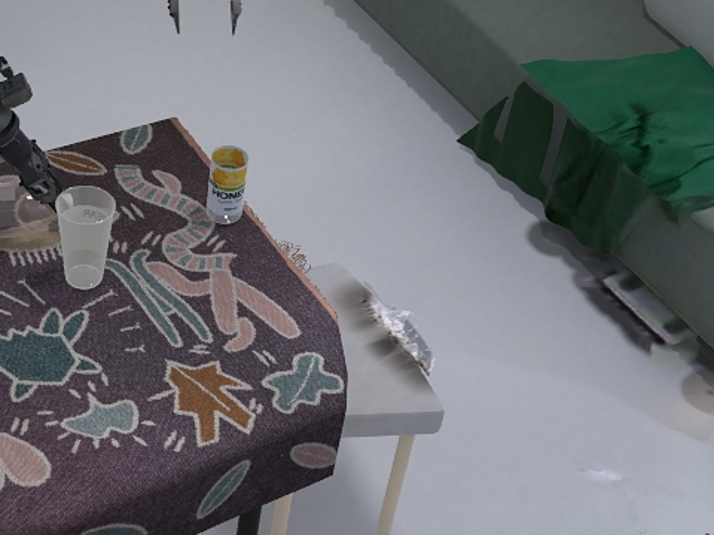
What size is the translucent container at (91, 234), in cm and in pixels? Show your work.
Actual size ≈ 16.1 cm
Edges: (85, 186), (85, 289)
Size in the image = 289 - 186 = 103 px
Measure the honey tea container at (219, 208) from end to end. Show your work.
Actual size ≈ 12.9 cm
Edges: (222, 224), (231, 145)
Size in the image = sqrt((231 - 222)^2 + (224 - 145)^2) = 80 px
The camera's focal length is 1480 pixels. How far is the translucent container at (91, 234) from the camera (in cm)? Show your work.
Depth = focal length * actual size / size in the image = 1480 * 16.1 / 103 = 231.3 cm
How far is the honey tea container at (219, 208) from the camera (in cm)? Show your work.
Depth = focal length * actual size / size in the image = 1480 * 12.9 / 80 = 238.7 cm
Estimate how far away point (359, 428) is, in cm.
258.3
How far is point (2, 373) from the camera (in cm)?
211.0
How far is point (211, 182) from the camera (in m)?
2.37
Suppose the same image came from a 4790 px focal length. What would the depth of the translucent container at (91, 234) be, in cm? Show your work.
Depth = focal length * actual size / size in the image = 4790 * 16.1 / 103 = 748.7 cm
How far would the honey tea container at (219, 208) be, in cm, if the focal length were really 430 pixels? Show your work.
Depth = focal length * actual size / size in the image = 430 * 12.9 / 80 = 69.3 cm
